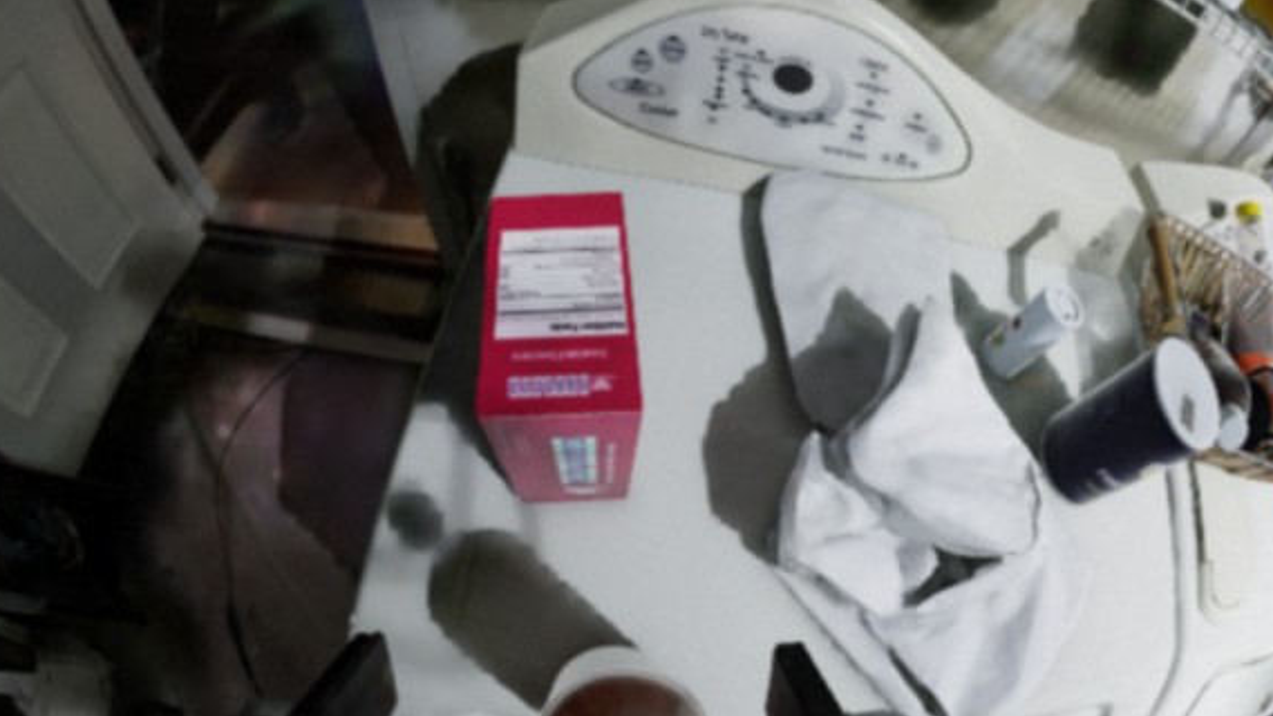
Query: how wide would u say the pink box at (573,247) is
(in metres)
Result: Approximately 0.065m
Query: Between the wooden slat basket at (1155,327) and the white cloth at (940,564), what's closest to the camera?
Result: The white cloth
Query: How far is the pink box at (573,247) from me, looking through this camera? (in metres)
Result: Approximately 0.261m
